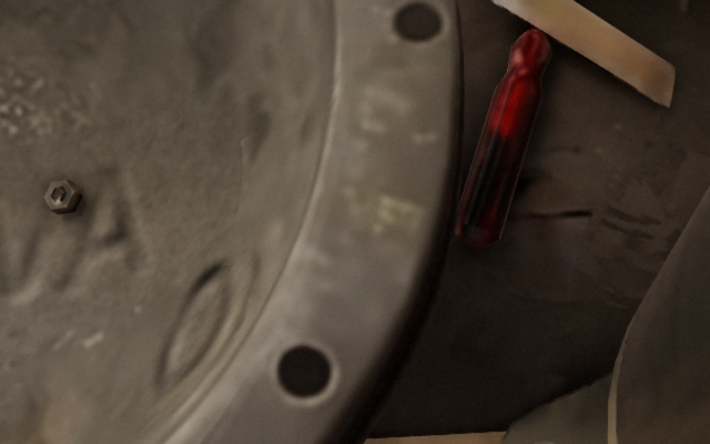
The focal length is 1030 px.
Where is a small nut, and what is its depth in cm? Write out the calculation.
Pixel: (72, 189)
Endpoints: (47, 189), (78, 204)
Span in pixels = √((78 - 47)² + (204 - 189)²) = 34 px
True span ≈ 1.1 cm
Depth = focal length × true span / span in pixels = 1030 × 1.1 / 34 = 33.3 cm
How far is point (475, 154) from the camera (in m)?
0.404
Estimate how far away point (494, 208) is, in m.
0.388
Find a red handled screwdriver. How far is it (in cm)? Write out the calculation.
Pixel: (498, 168)
Endpoints: (481, 130), (527, 144)
Span in pixels = √((527 - 481)² + (144 - 130)²) = 48 px
True span ≈ 1.9 cm
Depth = focal length × true span / span in pixels = 1030 × 1.9 / 48 = 40.8 cm
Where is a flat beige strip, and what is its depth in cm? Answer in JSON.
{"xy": [652, 72], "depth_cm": 41.5}
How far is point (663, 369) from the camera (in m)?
0.185
